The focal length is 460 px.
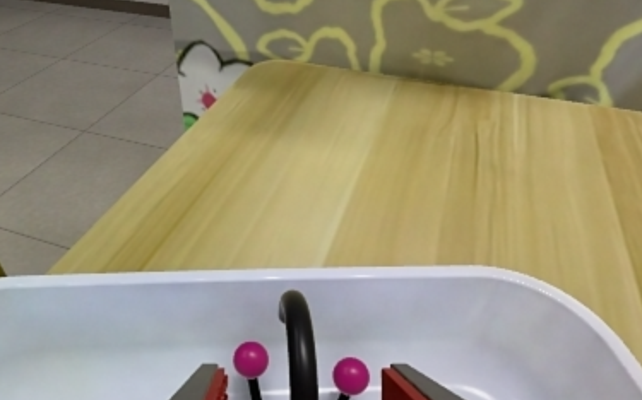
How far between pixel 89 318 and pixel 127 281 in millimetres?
36

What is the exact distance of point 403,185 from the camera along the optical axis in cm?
44.8

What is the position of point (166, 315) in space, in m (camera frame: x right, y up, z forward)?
(-0.088, -0.065, 0.247)

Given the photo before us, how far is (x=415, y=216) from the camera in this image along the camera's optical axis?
1.359 ft

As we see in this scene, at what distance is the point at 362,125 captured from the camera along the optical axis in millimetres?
532

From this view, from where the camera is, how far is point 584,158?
0.507 m

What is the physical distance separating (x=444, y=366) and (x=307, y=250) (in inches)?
5.24

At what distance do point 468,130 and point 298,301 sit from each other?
433mm

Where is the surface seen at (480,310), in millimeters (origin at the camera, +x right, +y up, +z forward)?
(87, -63, 274)

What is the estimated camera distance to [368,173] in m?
0.460

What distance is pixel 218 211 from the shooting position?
39.8 centimetres

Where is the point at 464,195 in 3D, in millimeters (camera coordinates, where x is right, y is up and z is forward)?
(125, 3, 443)

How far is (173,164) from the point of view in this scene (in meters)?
0.447

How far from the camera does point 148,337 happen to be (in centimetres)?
25.5

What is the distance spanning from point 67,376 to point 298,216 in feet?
0.709

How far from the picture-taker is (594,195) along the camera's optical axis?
1.500 feet

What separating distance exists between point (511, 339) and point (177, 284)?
19.1cm

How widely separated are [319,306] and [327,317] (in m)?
0.010
